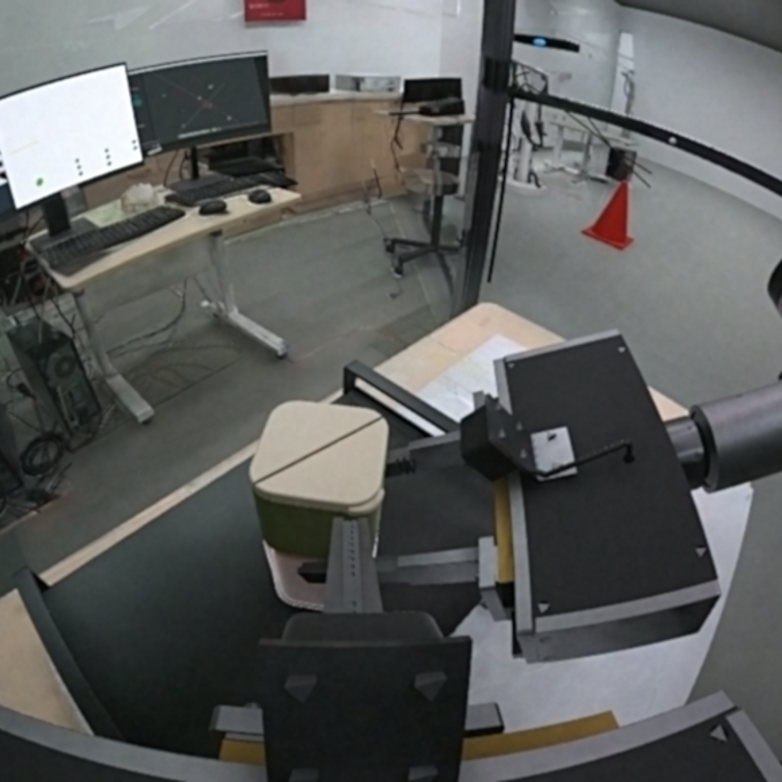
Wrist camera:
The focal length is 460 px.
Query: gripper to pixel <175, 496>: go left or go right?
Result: Left
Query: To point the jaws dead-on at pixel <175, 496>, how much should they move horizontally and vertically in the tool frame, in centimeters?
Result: 20.8 cm to the left; 17.7 cm down
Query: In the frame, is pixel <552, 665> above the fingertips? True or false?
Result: False
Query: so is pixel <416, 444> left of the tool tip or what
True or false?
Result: False
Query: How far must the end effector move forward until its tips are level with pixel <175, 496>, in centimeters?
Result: 33.0 cm
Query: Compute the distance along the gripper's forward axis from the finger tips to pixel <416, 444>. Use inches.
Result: 3.3 in
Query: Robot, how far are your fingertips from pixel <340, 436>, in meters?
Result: 0.056 m
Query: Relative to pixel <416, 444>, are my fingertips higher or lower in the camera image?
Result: Lower
